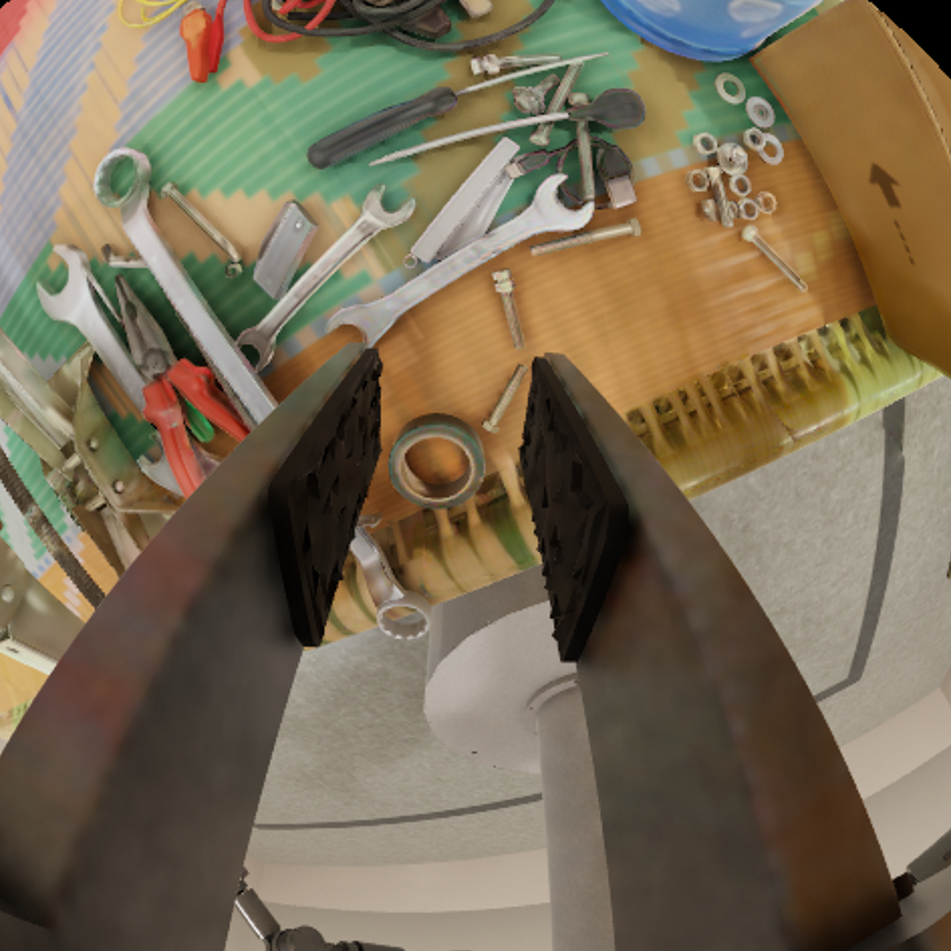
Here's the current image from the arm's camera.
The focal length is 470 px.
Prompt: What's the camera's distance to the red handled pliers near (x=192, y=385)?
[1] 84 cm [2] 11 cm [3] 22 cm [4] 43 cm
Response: 3

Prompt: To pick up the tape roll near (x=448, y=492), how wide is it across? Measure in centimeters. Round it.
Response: 5 cm

